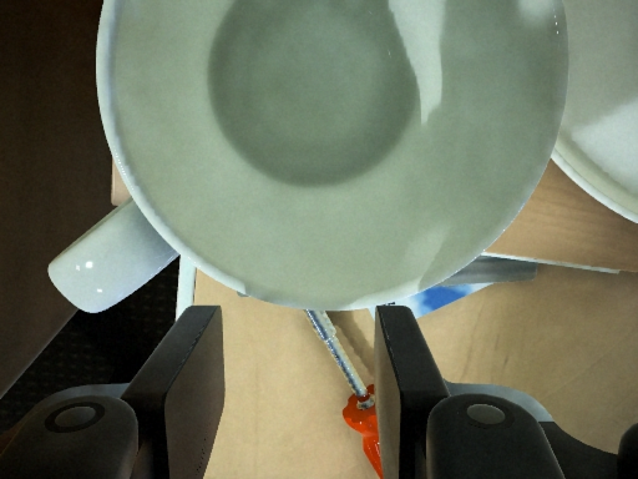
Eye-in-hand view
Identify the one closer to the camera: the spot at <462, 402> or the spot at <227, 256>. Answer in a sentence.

It looks like the spot at <462, 402> is nearer.

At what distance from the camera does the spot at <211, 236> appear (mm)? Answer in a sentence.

I'd estimate 118 mm.

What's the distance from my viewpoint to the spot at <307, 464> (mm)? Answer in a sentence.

It's about 297 mm away.

